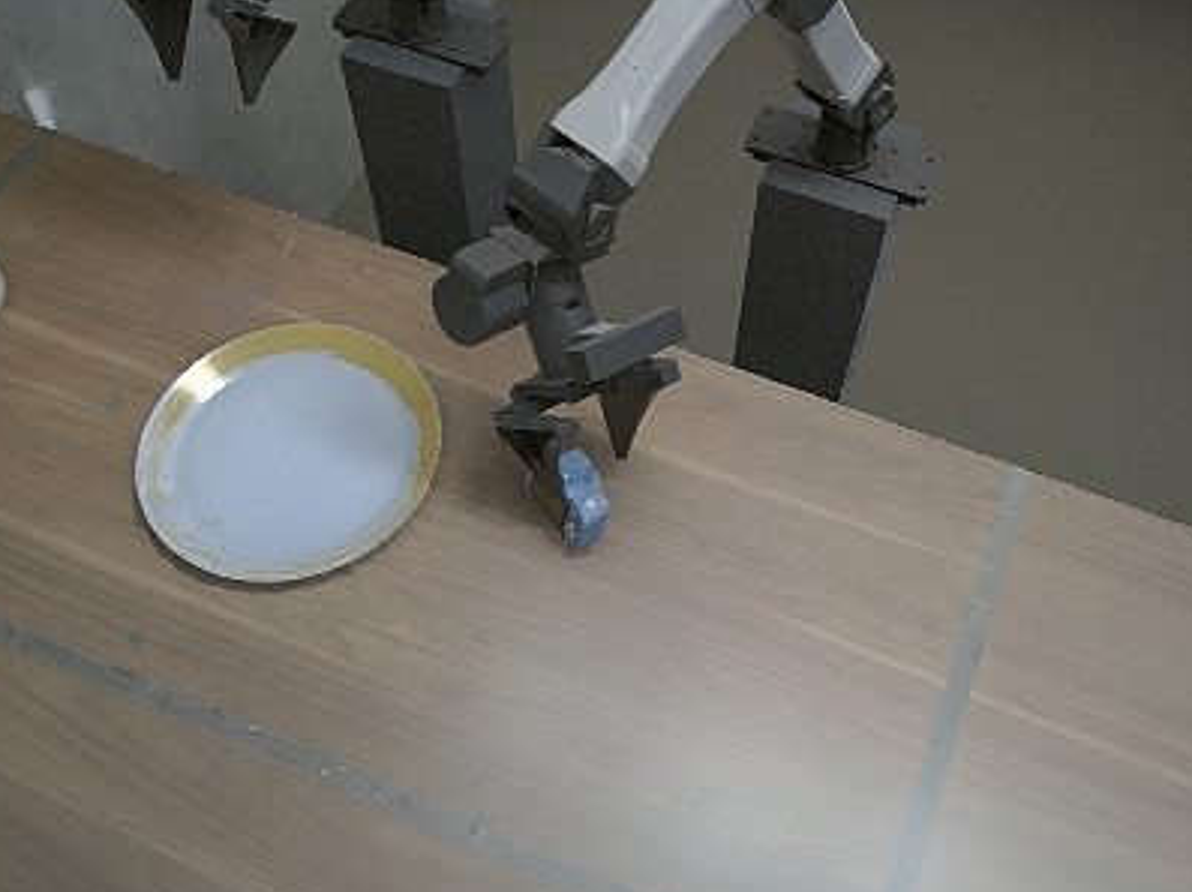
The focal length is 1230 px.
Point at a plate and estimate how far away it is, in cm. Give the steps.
Pixel: (352, 449)
Opposite edges: (141, 501), (435, 403)
Size in the image = sqrt((435 - 141)^2 + (501 - 403)^2) = 310 px
Physical size ≈ 25.9 cm
Depth = focal length * physical size / size in the image = 1230 * 25.9 / 310 = 102.8 cm
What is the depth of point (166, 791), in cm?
91.7
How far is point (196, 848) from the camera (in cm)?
89.4
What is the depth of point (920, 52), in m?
2.70
